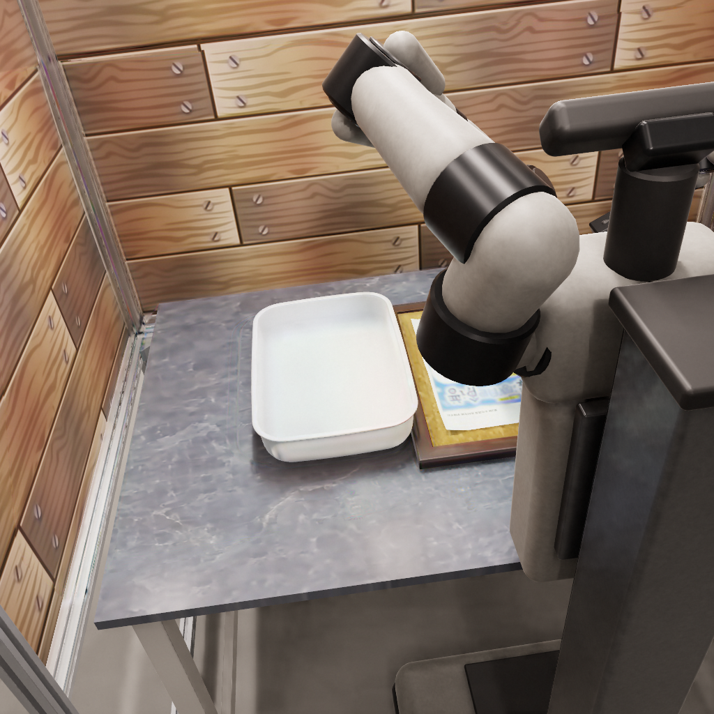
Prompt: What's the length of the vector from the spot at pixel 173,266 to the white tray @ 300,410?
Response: From the spot at pixel 173,266 to the white tray @ 300,410 it is 45.8cm.

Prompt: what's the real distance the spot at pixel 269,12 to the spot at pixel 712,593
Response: A straight line from the spot at pixel 269,12 to the spot at pixel 712,593 would be 102.4cm long.

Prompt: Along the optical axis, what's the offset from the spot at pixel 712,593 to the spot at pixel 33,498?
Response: The camera's distance to the spot at pixel 33,498 is greater than its distance to the spot at pixel 712,593 by 31.5cm.

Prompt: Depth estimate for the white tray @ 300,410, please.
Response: The white tray @ 300,410 has a depth from the camera of 113.9cm.

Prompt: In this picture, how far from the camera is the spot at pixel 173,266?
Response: The estimated depth of the spot at pixel 173,266 from the camera is 138.9cm.

